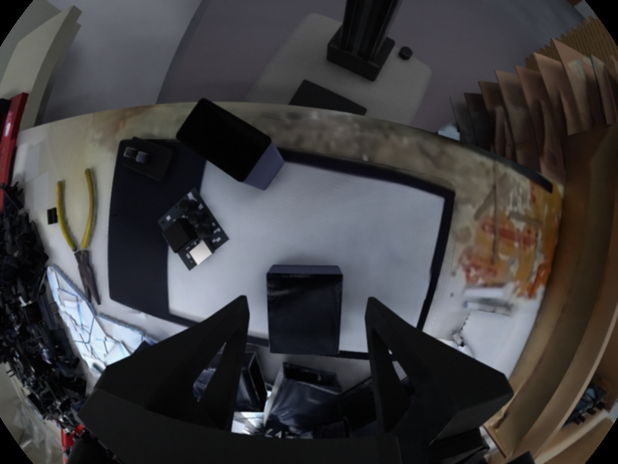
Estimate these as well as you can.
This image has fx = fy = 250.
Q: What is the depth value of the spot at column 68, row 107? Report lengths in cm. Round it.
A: 40 centimeters
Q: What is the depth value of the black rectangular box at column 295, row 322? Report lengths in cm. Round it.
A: 13 centimeters
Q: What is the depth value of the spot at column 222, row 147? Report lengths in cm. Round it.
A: 15 centimeters
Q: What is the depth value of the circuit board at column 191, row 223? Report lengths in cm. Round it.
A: 14 centimeters
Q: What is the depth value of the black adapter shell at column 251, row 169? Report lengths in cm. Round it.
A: 10 centimeters
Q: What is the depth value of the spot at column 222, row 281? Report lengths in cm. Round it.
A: 16 centimeters
